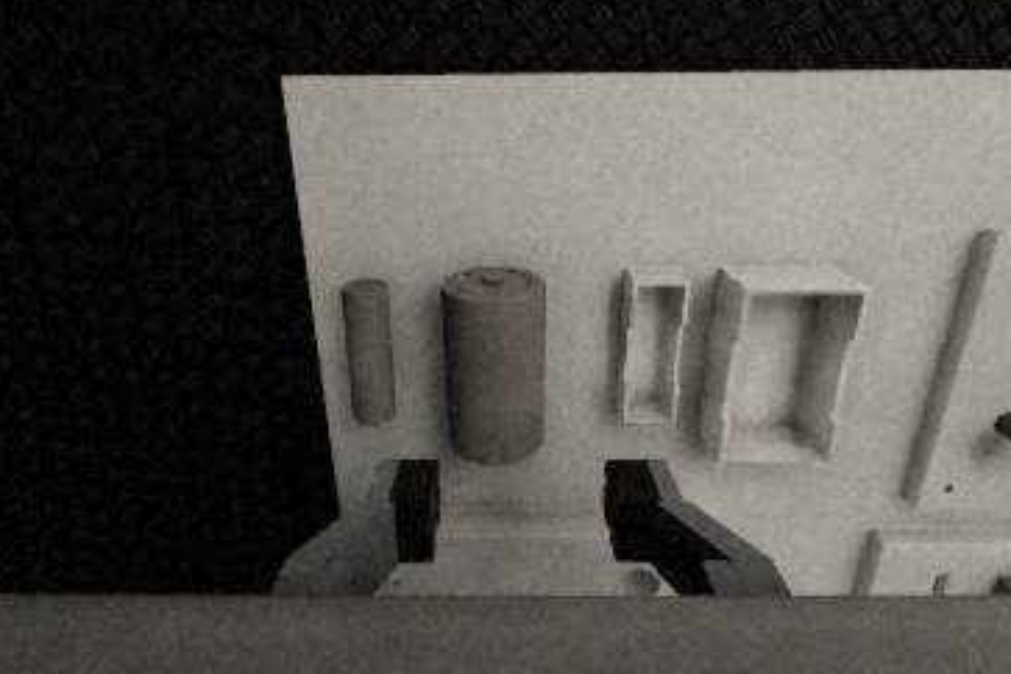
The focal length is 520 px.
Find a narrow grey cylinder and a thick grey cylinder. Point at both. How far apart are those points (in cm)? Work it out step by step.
Narrow grey cylinder: at (363, 310), depth ≈ 17.0 cm
Thick grey cylinder: at (486, 419), depth ≈ 16.2 cm
Offset across the image ≈ 5.2 cm
Depth offset = 17.0 - 16.2 = 0.8 cm
Straight-line distance = sqrt(offset across the image^2 + depth offset^2) = sqrt(5.2^2 + 0.8^2) = 5.3 cm
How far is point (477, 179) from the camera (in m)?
0.170
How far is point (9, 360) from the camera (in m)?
0.204
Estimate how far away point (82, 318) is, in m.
0.198
